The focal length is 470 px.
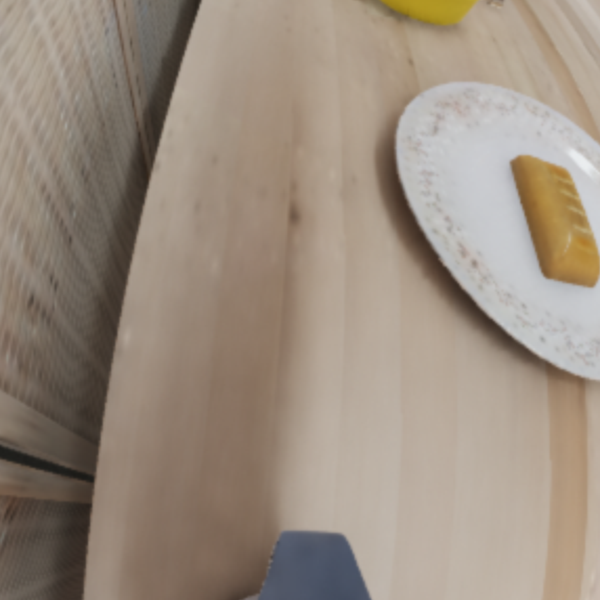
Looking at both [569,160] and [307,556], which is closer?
[307,556]

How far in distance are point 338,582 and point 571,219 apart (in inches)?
11.13

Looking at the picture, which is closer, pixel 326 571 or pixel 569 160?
pixel 326 571

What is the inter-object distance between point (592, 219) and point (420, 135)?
0.158 m

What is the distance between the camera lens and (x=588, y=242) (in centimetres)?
29.0

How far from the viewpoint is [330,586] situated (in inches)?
4.93

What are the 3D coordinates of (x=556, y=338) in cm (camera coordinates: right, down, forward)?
(15.9, 1.3, 26.7)

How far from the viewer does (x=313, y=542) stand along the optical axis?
140 mm

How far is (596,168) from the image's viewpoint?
35.9cm

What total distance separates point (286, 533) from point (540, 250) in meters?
0.259

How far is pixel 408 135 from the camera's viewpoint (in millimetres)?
311

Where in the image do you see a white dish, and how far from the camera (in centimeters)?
(552,319), 27.8 centimeters

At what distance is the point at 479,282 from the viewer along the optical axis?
0.269 m

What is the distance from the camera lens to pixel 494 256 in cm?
29.4

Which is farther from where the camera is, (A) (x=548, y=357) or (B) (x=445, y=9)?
(B) (x=445, y=9)

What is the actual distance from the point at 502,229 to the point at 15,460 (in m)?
1.026

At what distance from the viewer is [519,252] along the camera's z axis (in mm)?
303

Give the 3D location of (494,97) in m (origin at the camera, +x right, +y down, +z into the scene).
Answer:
(0.163, -0.179, 0.360)
